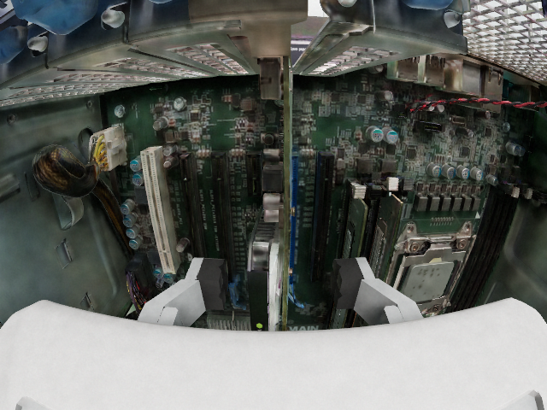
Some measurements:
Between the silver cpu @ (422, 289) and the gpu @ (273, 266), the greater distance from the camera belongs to the silver cpu.
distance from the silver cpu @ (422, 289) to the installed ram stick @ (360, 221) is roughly 11 cm
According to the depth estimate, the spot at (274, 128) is 15 cm from the camera.
